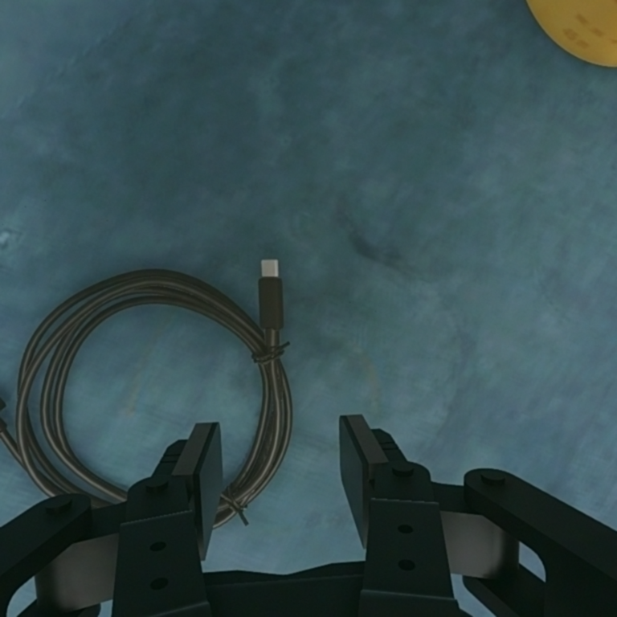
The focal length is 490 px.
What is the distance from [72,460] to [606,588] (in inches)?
7.82

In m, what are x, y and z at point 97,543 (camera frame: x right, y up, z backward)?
(-0.042, -0.047, -0.097)

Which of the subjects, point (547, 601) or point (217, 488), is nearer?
point (547, 601)

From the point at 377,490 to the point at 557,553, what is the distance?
0.111ft

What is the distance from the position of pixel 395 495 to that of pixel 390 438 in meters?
0.042

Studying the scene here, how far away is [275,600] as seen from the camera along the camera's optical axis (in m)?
0.073

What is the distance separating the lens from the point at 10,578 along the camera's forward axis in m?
0.080

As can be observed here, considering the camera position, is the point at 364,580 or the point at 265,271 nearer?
the point at 364,580

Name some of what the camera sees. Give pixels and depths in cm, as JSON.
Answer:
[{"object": "grey cable", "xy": [261, 349], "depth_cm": 20.3}]

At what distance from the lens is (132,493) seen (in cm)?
10.3

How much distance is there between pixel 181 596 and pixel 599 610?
0.064 meters

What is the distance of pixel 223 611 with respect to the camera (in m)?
0.071

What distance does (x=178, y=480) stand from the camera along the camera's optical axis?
108 mm

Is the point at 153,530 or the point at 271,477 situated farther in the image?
the point at 271,477

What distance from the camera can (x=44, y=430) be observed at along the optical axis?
203 mm

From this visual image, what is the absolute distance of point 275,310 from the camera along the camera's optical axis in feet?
0.633

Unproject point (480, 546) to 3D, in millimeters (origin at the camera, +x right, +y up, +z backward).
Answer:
(36, -50, -101)

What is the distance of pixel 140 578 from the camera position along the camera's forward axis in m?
0.069
